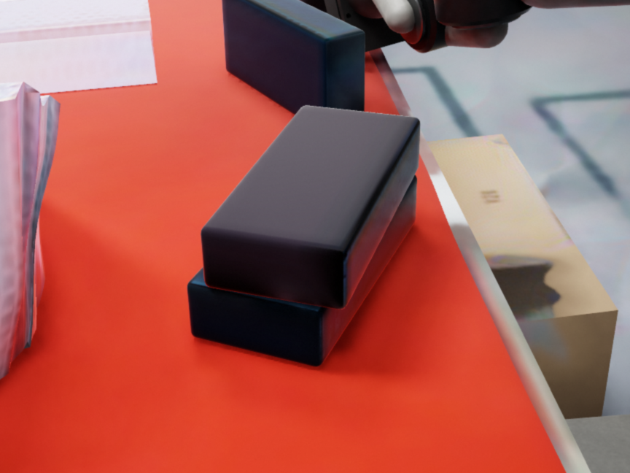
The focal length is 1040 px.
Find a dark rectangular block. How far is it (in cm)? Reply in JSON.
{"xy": [320, 63], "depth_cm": 70.6}
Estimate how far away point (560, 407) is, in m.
1.418
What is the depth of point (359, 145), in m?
0.556
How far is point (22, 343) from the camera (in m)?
0.520
